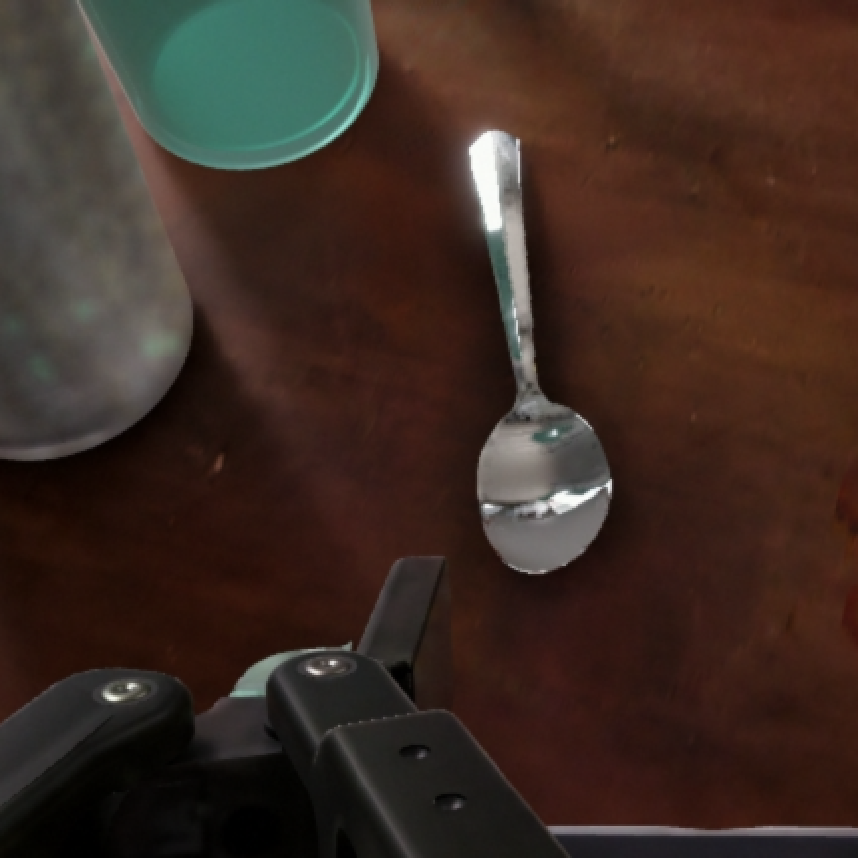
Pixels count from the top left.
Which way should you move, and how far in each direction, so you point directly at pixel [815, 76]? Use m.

0.055 m right / 0.072 m up.

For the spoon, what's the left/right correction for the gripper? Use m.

0.015 m left.

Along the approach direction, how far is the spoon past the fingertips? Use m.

0.133 m.

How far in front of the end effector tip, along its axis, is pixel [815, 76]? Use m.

0.216 m.

